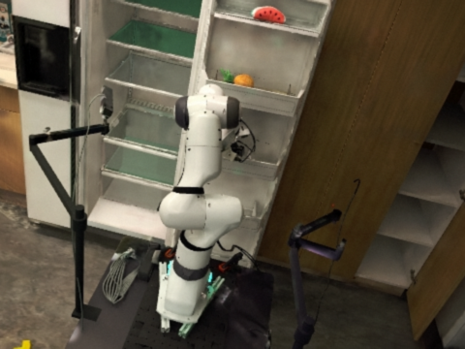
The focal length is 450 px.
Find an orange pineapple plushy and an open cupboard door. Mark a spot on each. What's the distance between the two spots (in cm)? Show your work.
Orange pineapple plushy: at (240, 79), depth ≈ 187.5 cm
Open cupboard door: at (435, 273), depth ≈ 240.3 cm
Difference across the image ≈ 140.5 cm
Depth difference = 240.3 - 187.5 = 52.8 cm
Total distance = sqrt(difference across the image^2 + depth difference^2) = sqrt(140.5^2 + 52.8^2) = 150.1 cm
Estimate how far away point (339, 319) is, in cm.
260.1
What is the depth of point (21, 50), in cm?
207.5
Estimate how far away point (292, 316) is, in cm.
256.2
